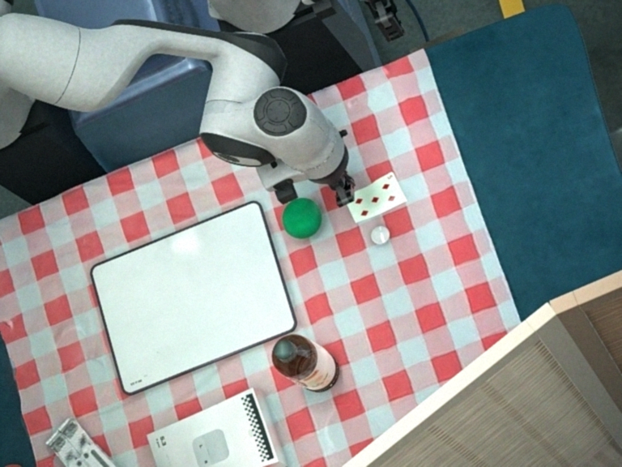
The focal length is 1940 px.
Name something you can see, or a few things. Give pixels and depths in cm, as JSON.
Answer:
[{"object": "playing card", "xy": [380, 190], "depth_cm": 300.1}, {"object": "white folded laptop stand", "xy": [74, 444], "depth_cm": 304.1}, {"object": "white board", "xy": [203, 320], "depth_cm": 303.4}, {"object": "brown bottle", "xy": [308, 364], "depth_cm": 280.8}, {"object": "green ball", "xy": [301, 219], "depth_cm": 296.9}]

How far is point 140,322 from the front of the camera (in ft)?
10.058

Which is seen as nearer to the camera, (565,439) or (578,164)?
(565,439)

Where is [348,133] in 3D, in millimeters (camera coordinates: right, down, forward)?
(59, -157, 3042)

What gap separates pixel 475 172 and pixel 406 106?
0.158 m

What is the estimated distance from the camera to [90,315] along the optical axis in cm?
309.9

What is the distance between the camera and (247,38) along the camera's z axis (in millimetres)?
2691

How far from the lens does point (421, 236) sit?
2964 millimetres

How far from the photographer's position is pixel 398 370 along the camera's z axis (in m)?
2.920

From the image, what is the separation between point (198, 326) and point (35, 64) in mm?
635

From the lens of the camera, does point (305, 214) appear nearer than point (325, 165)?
No

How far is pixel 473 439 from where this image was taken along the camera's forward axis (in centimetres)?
199.3

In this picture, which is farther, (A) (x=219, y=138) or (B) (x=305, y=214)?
(B) (x=305, y=214)

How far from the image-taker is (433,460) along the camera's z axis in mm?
1968

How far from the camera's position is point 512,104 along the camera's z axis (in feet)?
9.767

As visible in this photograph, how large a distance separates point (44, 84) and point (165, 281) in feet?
1.923

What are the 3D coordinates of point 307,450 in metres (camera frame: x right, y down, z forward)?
(-0.006, 0.328, 2.929)

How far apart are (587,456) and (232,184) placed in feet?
2.937
